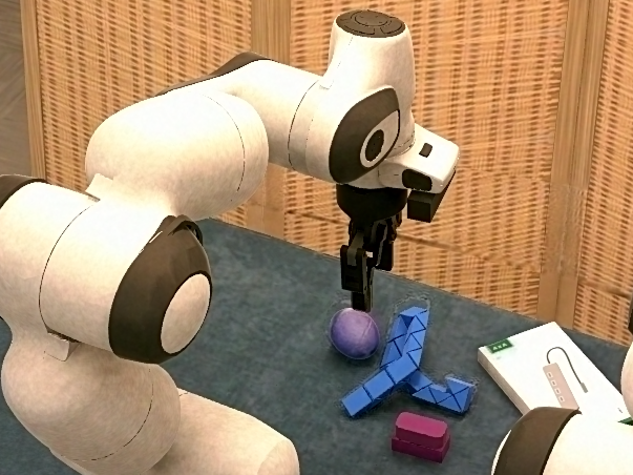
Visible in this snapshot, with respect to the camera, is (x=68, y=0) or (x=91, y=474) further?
(x=68, y=0)

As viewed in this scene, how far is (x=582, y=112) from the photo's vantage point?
122.35 inches

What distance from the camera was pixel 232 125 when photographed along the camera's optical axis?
1651 millimetres

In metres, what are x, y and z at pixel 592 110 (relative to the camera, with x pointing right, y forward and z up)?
(0.436, 3.090, 0.200)

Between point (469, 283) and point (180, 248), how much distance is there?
180.4 centimetres

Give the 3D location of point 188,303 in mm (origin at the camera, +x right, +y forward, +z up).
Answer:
(-99, 1537, -51)

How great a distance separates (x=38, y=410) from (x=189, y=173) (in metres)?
0.224

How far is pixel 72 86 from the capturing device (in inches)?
128.07

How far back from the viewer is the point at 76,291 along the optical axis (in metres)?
1.535

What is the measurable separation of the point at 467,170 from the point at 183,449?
4.693 feet

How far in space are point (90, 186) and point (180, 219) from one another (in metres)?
0.085

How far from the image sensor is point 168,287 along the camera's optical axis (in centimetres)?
152.2

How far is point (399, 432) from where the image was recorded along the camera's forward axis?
2.334m

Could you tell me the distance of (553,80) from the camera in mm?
3070

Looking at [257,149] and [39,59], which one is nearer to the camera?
[257,149]

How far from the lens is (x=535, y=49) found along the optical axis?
3026 millimetres

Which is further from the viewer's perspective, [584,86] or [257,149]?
[584,86]
